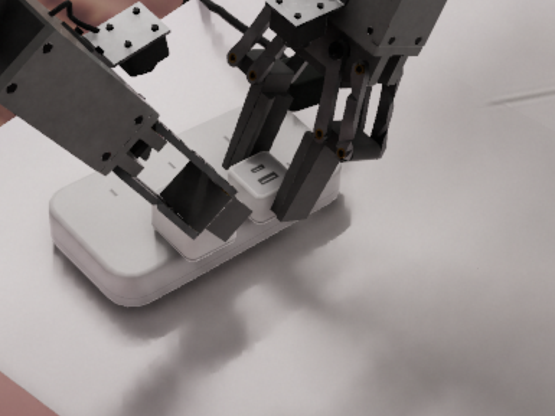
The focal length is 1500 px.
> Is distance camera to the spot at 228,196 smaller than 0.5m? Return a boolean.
false
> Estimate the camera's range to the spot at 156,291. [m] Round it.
~0.88m
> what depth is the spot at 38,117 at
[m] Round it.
~0.66m
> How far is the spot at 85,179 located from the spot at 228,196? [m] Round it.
~0.20m
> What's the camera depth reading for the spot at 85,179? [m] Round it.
~0.92m
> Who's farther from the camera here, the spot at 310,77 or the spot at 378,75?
the spot at 310,77
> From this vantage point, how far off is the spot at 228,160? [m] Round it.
~0.91m
